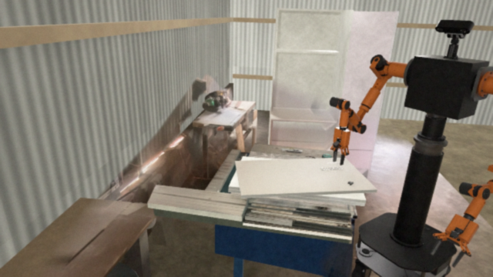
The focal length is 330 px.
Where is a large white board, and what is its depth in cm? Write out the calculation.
Position in the image: (276, 174)
Edges: (238, 179), (362, 174)
Span in the image = √((362 - 238)² + (179 - 174)²) = 124 px
True span ≈ 71.1 cm
Distance from the camera = focal length × true span / span in the image = 330 × 71.1 / 124 = 189.2 cm
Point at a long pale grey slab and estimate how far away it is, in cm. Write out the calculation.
Position in the image: (219, 203)
Edges: (151, 195), (246, 208)
Span in the image = √((246 - 151)² + (208 - 195)²) = 96 px
True span ≈ 49.5 cm
Distance from the camera = focal length × true span / span in the image = 330 × 49.5 / 96 = 170.2 cm
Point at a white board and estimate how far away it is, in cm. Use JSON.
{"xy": [349, 198], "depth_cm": 165.2}
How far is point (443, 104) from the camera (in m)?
1.604
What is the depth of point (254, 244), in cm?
173.7
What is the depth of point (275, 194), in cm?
163.7
